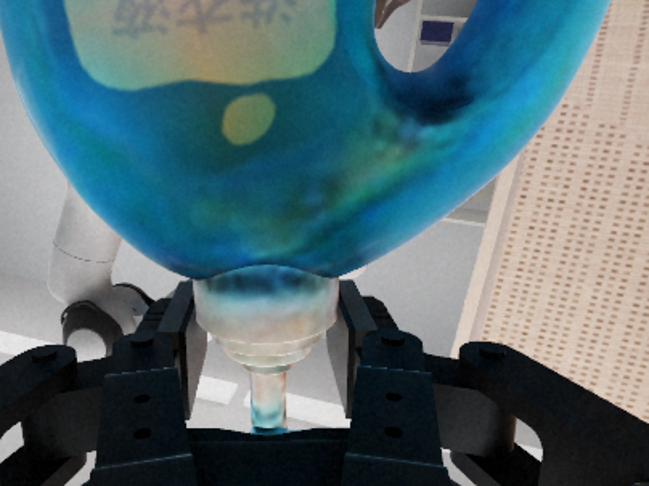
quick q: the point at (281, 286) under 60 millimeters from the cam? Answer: no
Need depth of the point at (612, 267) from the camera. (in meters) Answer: The point at (612, 267) appears at a camera distance of 1.27 meters.
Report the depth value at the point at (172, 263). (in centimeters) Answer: Measured from the camera, the point at (172, 263) is 12 centimeters away.
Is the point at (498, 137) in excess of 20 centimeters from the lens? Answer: no
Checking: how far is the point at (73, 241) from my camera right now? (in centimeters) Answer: Seen from the camera, the point at (73, 241) lies at a depth of 86 centimeters.
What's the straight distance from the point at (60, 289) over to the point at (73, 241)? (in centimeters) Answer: Between the point at (60, 289) and the point at (73, 241), the distance is 9 centimeters.
